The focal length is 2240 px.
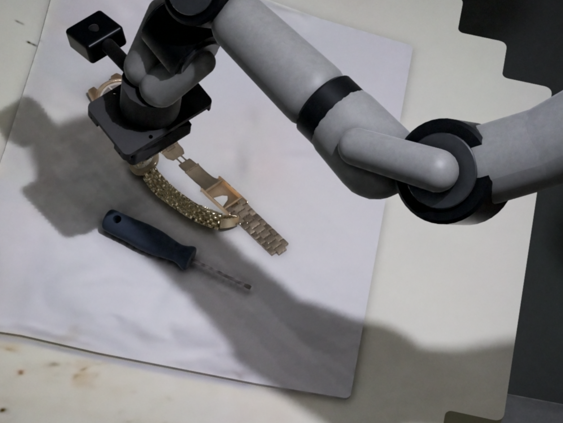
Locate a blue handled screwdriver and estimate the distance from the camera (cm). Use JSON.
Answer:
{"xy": [166, 244], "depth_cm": 220.2}

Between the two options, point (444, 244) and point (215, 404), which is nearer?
point (215, 404)

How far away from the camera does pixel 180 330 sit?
216.7 centimetres

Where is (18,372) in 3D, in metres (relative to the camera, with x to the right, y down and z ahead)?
(-0.249, 0.153, 2.121)

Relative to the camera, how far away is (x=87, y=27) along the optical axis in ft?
6.959

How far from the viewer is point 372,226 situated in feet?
7.458

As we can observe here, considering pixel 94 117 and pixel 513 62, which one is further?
pixel 513 62

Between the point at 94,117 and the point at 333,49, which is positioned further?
the point at 333,49

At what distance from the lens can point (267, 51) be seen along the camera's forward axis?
1.926 meters

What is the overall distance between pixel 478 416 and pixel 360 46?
0.479 m

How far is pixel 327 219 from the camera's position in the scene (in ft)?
7.457

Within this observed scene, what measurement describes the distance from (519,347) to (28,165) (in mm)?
1075

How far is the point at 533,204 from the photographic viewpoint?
232.1 cm

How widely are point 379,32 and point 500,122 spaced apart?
2.033 ft

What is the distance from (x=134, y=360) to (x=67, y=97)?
0.335 metres

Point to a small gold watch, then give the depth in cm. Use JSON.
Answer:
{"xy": [141, 168], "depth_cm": 226.8}

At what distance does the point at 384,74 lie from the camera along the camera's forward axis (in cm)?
240.5

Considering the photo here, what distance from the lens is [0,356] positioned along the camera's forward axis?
83.86 inches

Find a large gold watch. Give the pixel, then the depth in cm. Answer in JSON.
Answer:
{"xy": [272, 243], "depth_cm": 224.1}

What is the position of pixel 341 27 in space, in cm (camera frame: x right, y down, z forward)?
(6.5, -20.1, 244.2)
